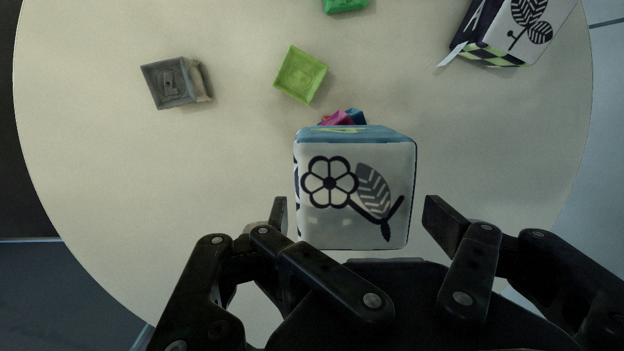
forward reach from the jaw tips to the grey cube at (160, 78): 187 millimetres
the yellow-green cube at (301, 72) fingertip range: 210 millimetres
the grey cube at (160, 78) vertical misalignment, end effector frame: 84 millimetres up
jaw alignment to the spot at (521, 60): 222 millimetres to the right, 104 millimetres up
fingertips to the spot at (191, 142): 321 millimetres
Wrist camera up/down from the tool axis toward the spot at (265, 6): up
